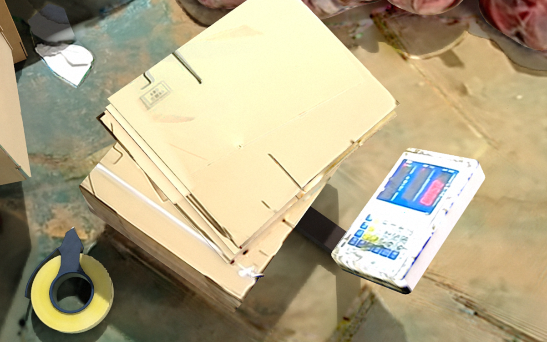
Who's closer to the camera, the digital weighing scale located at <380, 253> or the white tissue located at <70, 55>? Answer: The digital weighing scale.
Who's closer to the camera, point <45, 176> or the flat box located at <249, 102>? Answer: The flat box located at <249, 102>.
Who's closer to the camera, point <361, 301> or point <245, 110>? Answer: Point <245, 110>.
